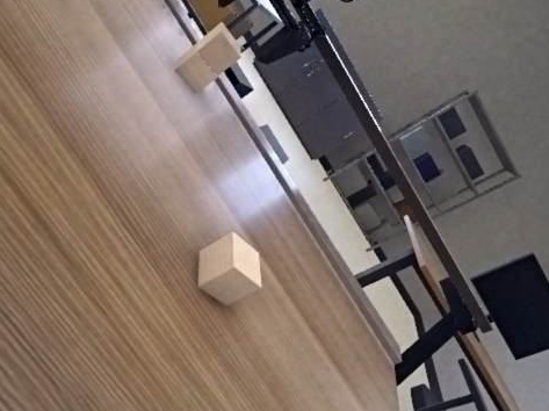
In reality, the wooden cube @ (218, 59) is 3.5 centimetres wide.
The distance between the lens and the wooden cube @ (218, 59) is 37.4 centimetres.
